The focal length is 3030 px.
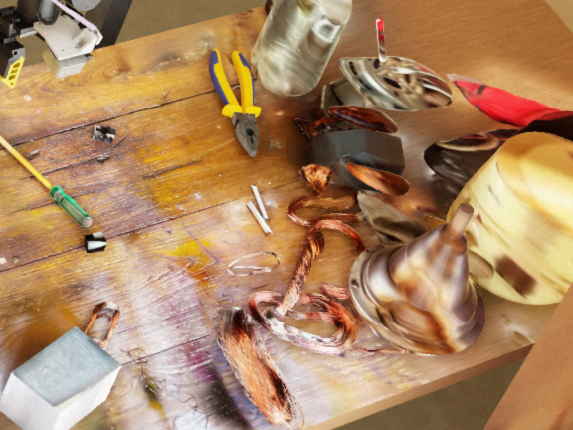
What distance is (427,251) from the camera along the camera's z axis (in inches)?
162.56

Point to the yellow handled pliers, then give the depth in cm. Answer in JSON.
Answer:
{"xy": [246, 118], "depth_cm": 436.4}

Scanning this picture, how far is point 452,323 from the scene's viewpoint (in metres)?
4.17

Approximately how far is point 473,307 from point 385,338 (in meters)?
0.13

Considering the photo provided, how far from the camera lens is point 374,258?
4.21 m

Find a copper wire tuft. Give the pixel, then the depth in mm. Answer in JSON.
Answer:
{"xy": [237, 322], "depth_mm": 4069}

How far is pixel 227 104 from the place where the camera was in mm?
4380

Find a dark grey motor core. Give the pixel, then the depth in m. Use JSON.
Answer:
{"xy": [363, 152], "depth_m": 4.328}

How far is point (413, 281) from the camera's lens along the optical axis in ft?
13.59

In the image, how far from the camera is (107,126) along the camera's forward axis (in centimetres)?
426.4

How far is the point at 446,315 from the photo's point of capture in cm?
416.0

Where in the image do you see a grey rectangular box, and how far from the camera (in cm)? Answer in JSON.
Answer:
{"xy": [77, 387], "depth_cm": 384.0}

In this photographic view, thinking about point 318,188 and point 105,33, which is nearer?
point 318,188

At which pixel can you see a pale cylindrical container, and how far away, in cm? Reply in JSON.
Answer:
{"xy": [288, 37], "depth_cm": 437.5}

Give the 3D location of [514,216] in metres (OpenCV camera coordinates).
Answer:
(0.318, 0.002, 4.229)

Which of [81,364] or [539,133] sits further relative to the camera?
[539,133]

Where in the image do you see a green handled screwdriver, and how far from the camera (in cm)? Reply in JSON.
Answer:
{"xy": [60, 195], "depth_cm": 414.2}

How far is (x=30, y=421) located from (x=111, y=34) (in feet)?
3.08

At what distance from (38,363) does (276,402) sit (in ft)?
1.13

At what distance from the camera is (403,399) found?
4148mm

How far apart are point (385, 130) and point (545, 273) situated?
1.057ft

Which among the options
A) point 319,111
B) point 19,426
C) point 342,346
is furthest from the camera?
point 319,111

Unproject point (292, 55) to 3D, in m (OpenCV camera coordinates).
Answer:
(0.009, -0.231, 4.392)
